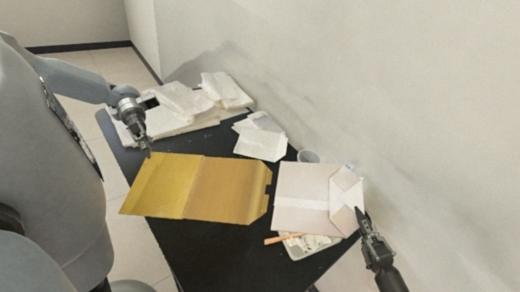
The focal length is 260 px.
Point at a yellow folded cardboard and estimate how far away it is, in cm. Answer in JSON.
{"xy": [223, 190], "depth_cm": 62.8}
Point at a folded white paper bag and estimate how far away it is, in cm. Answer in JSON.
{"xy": [321, 208], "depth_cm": 57.6}
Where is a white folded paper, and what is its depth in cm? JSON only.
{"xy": [267, 151], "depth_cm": 100.7}
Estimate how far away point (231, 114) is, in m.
1.176
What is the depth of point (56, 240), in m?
0.282
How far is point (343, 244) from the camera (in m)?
0.780
